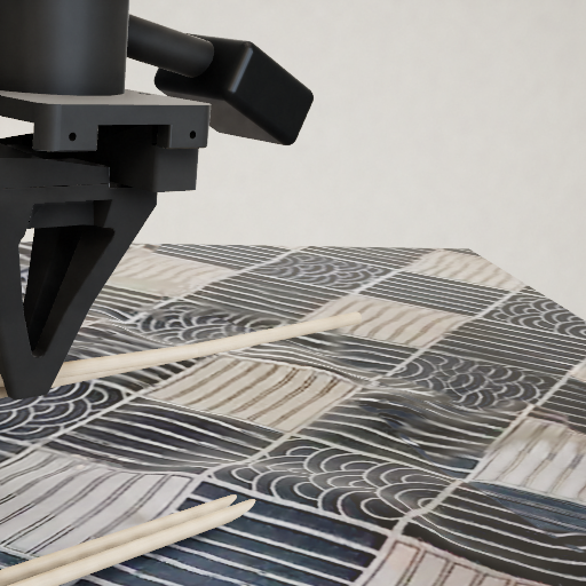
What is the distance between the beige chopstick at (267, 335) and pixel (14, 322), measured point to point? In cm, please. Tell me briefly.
It's about 13.1 cm.

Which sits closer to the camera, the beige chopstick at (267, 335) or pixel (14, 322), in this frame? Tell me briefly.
Pixel (14, 322), it seems.

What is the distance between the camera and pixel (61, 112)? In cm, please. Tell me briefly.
36.9 cm from the camera.

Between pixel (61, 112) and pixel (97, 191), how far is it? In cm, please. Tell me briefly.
Somewhere around 4.9 cm.

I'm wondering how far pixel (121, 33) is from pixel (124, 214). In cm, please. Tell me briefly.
Best guess: 5.7 cm.

